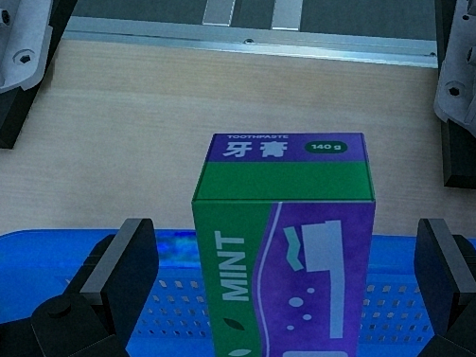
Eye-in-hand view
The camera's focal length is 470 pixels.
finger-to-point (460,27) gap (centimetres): 30.2
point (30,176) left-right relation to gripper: left
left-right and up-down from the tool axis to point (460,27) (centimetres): right 13.6 / up 2.3
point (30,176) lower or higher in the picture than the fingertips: higher
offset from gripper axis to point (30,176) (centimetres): left 19.9 / down 7.1
